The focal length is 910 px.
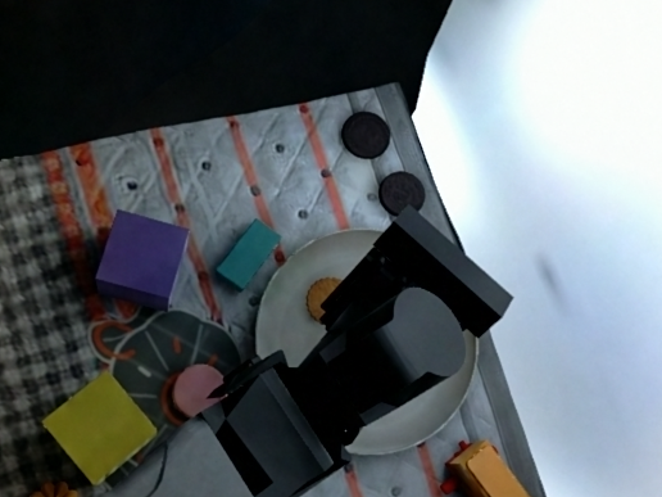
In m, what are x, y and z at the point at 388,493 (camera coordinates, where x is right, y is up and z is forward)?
(0.049, -0.208, 0.775)

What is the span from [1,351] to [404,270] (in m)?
0.361

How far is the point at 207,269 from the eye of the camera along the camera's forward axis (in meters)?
0.792

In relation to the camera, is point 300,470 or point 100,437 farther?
point 100,437

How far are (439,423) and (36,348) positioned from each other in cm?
34.2

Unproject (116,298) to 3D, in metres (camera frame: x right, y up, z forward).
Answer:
(-0.181, -0.042, 0.769)

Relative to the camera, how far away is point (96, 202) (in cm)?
78.7

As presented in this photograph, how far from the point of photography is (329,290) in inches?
31.55

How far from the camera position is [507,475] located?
2.453 ft

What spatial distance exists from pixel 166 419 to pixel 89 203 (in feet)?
0.644

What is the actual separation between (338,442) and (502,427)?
30.3cm

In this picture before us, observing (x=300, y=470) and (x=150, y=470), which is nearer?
(x=150, y=470)

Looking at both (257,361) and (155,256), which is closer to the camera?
(257,361)

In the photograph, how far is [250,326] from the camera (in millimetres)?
788

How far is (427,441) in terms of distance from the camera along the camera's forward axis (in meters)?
0.793

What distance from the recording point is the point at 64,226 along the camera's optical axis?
0.777m

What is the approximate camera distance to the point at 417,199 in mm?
837

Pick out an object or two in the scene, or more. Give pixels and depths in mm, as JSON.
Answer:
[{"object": "purple cube", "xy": [125, 269], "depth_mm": 717}, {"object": "teal block", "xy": [248, 263], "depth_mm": 783}, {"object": "yellow cube", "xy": [82, 425], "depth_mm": 685}, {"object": "dark cookie", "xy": [394, 191], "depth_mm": 834}]
